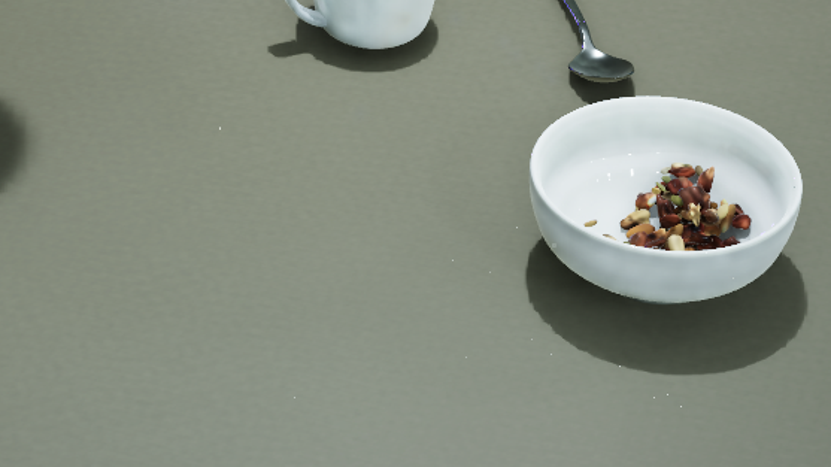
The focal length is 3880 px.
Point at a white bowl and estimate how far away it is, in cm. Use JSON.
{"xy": [654, 136], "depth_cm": 240.2}
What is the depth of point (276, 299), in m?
2.337
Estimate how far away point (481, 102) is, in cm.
251.3
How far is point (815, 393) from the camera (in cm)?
226.9
